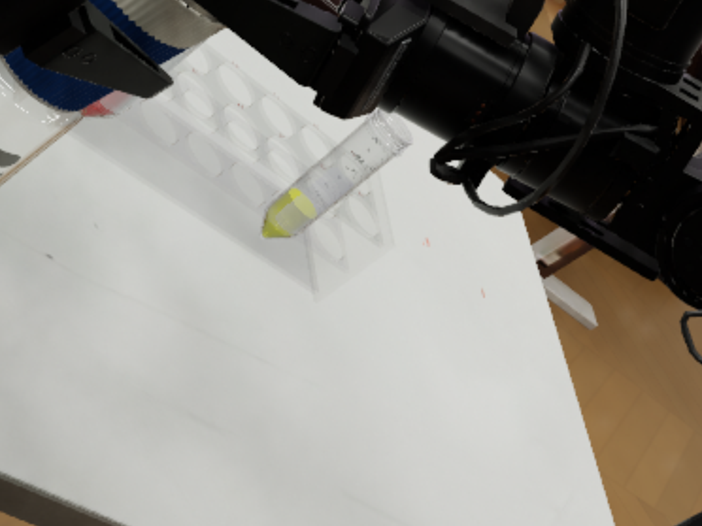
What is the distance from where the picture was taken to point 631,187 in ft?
2.094

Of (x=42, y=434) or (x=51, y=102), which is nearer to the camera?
(x=51, y=102)

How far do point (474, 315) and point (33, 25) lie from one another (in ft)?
2.232

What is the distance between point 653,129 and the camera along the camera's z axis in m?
0.623

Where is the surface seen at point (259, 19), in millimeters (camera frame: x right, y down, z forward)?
(-35, -93, 585)

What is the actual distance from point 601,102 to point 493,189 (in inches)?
33.34

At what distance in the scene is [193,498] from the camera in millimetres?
776

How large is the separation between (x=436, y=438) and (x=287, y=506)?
0.680 ft

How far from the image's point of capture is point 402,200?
1.197 m

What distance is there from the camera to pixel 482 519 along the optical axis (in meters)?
1.014

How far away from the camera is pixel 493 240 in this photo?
1311 millimetres

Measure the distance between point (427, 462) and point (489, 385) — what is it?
0.159 meters

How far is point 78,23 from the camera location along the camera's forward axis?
1.829ft

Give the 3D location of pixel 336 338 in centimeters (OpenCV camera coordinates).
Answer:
(-0.9, 4.8, 98.7)

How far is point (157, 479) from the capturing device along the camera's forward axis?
0.761 meters

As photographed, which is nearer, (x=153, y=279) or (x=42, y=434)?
(x=42, y=434)

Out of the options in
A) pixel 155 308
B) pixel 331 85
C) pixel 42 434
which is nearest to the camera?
pixel 331 85
